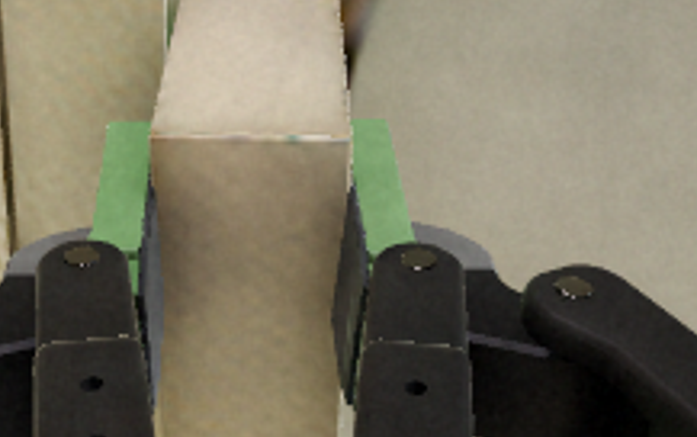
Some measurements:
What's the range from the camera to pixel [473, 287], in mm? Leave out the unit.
161
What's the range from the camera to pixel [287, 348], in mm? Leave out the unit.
188
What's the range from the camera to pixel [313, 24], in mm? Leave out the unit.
205
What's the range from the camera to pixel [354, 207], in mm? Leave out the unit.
170
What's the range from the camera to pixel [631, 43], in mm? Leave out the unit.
398
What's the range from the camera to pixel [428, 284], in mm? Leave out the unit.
151
